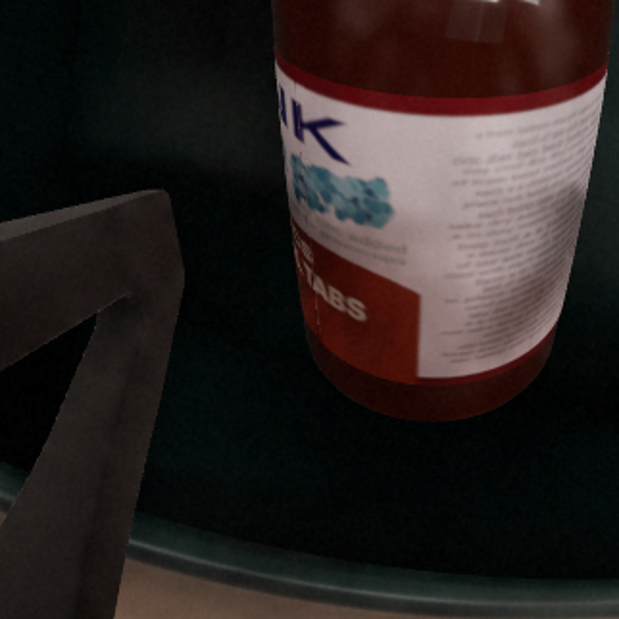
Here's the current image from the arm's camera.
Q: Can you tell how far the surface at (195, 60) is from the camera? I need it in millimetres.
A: About 105 millimetres
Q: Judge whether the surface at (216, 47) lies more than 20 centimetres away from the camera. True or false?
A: False
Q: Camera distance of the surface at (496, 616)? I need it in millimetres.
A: About 96 millimetres
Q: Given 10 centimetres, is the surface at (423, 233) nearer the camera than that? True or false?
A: True
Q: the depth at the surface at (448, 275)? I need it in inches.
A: About 2.9 inches
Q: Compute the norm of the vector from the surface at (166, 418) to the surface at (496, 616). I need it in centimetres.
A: About 7.7 centimetres
